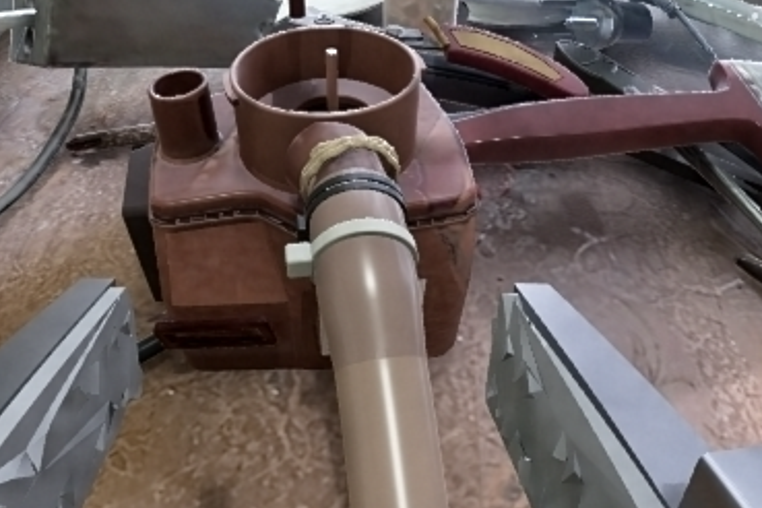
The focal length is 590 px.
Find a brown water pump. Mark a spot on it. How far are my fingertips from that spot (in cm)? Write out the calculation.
Where the fingertips would meet: at (312, 346), depth ≈ 7.0 cm
Brown water pump: at (184, 226), depth ≈ 13.6 cm
Ahead = object depth - fingertip depth = 13.6 - 7.0 = 6.6 cm
Right of the fingertips ≈ -3.1 cm
Down from the fingertips ≈ -2.2 cm
Straight-line distance = √(ahead² + right² + down²) = √(6.6² + (-3.1)² + (-2.2)²) = 7.6 cm
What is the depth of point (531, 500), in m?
0.051
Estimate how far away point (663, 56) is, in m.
0.284
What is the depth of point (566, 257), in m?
0.188
